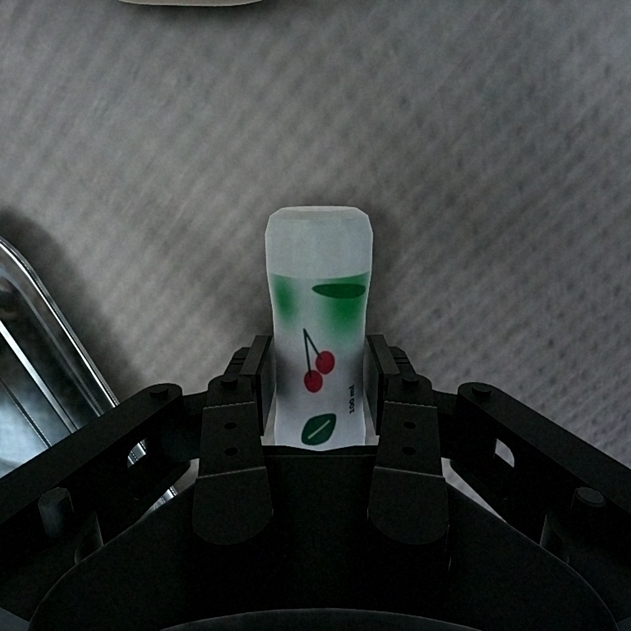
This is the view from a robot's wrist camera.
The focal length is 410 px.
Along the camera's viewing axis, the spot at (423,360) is 182 mm out.
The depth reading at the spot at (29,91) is 150 mm.
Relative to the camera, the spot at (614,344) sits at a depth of 180 mm.
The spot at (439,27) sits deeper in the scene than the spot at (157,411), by 41 mm.
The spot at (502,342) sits 180 mm from the camera.
